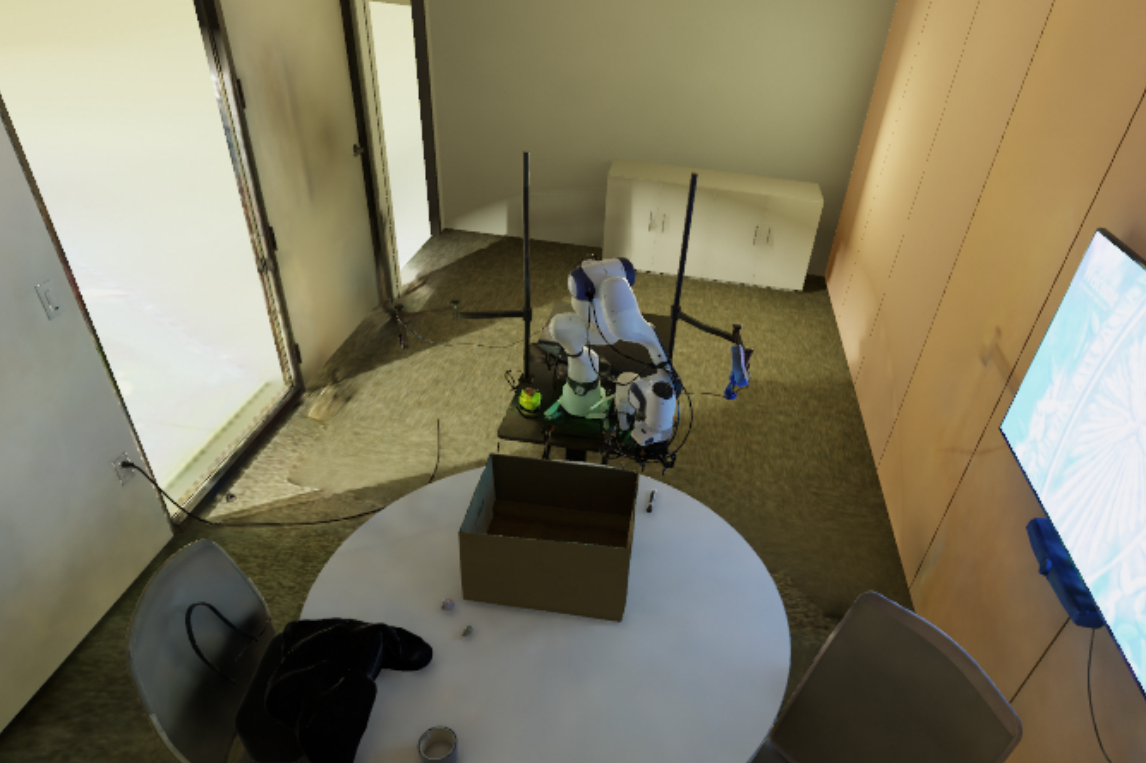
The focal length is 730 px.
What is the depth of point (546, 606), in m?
2.072
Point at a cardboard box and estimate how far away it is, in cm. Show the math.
Pixel: (560, 528)
Opposite edges: (461, 525), (633, 546)
Size in the image = sqrt((633 - 461)**2 + (546 - 525)**2) = 173 px
Real size ~ 50.6 cm
Distance = focal length * real size / size in the image = 730 * 50.6 / 173 = 213.5 cm
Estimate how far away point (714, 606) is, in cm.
216.5
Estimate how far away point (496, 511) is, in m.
2.358
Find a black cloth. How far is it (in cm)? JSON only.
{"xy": [342, 671], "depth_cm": 176.4}
